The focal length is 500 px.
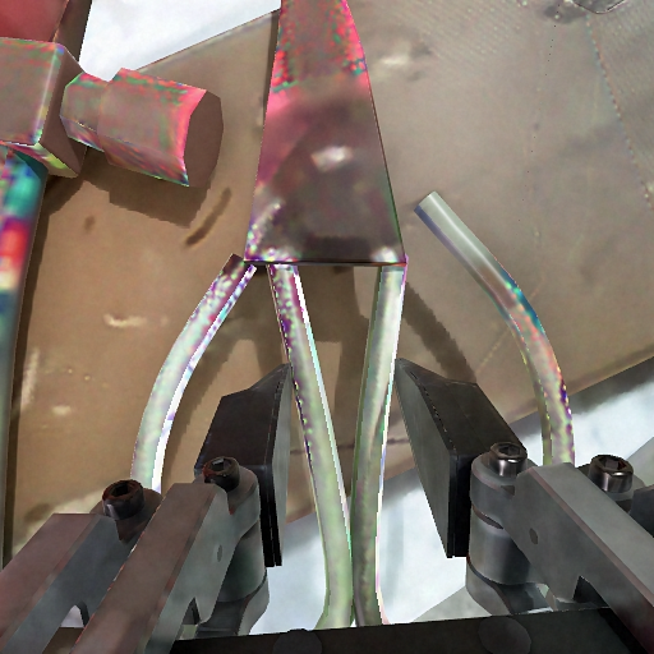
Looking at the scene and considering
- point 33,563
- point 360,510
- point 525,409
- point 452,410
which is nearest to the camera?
point 33,563

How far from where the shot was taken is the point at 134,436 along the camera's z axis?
0.17 meters

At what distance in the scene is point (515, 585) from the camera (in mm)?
73

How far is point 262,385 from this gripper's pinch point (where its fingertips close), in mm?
33

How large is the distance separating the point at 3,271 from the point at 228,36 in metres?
0.11

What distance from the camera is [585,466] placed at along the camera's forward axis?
7.3 cm

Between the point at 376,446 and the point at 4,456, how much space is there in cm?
12.0

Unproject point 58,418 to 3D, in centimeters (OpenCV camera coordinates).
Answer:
(-9.3, 3.1, 17.2)

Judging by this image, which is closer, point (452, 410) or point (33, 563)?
point (33, 563)

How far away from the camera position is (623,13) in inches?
7.10

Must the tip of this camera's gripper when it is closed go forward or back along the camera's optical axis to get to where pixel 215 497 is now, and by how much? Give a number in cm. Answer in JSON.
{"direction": "back", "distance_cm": 8.0}

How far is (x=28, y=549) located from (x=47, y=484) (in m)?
0.14

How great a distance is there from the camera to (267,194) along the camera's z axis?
0.13m

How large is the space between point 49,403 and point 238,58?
138 millimetres

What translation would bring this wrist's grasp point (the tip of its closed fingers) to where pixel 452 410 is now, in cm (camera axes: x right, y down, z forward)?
(1.9, 0.4, -4.6)

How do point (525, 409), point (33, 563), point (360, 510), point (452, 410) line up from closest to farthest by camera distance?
point (33, 563)
point (452, 410)
point (360, 510)
point (525, 409)

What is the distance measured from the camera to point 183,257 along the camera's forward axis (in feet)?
0.57

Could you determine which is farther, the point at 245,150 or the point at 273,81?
the point at 245,150

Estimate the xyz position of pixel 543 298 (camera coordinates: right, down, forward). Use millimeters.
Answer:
(75, -10, 174)

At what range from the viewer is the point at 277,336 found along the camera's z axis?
6.79 inches

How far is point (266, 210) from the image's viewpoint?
0.13m

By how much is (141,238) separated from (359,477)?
11.1cm

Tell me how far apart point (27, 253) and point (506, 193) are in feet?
0.53

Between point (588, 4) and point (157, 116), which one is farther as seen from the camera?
point (588, 4)

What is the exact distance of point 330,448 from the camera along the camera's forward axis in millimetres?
132

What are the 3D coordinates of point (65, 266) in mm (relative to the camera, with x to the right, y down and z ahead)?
(-91, -21, 174)

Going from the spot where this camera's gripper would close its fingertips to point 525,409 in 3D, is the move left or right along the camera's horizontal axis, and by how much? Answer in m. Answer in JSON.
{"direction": "right", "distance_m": 0.064}
